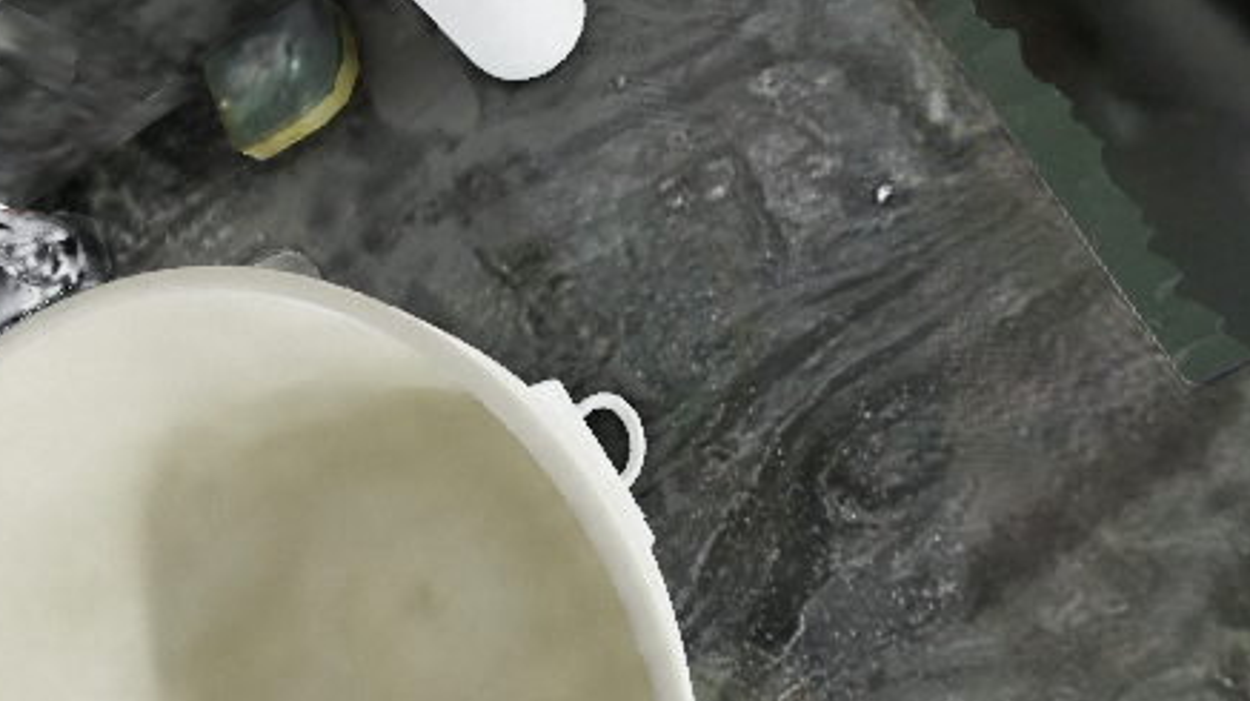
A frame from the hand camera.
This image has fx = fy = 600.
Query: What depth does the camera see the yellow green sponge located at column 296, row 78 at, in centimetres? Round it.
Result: 35 cm
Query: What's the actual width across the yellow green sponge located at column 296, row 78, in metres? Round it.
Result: 0.09 m
